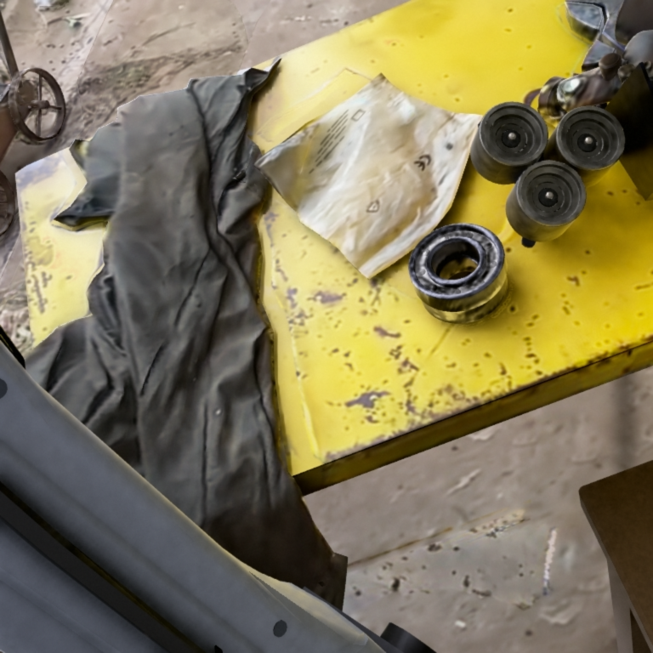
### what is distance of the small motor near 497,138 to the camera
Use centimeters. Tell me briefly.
Around 50.2 cm.

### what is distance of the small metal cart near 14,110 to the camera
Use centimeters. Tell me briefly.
Around 205.3 cm.

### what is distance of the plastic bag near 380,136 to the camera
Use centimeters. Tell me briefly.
Around 60.2 cm.

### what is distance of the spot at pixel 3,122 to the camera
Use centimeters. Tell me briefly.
Around 204.9 cm.

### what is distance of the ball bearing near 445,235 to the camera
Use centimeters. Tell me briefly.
Around 52.2 cm.

